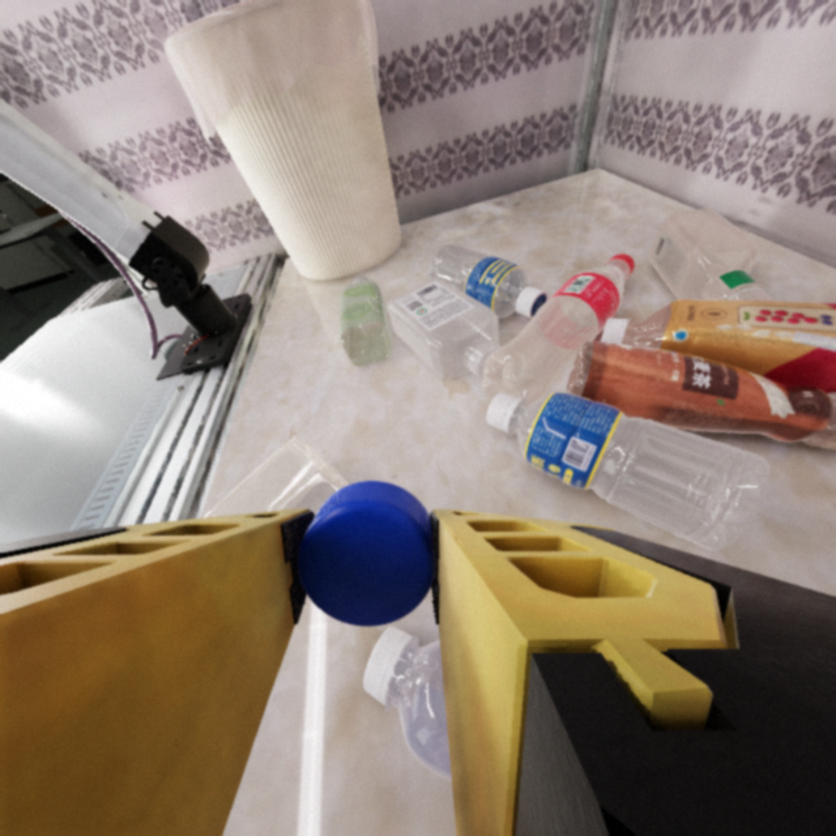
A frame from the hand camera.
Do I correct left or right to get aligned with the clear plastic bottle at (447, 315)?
right
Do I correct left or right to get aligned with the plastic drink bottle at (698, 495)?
right
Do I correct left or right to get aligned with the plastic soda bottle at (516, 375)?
right
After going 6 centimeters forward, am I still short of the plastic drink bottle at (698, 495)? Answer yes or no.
yes
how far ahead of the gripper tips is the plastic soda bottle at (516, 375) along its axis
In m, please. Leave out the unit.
0.177
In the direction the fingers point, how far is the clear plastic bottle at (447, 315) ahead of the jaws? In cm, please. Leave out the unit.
26.8
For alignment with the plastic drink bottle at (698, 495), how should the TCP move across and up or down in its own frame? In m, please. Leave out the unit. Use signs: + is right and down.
[0.165, 0.030]
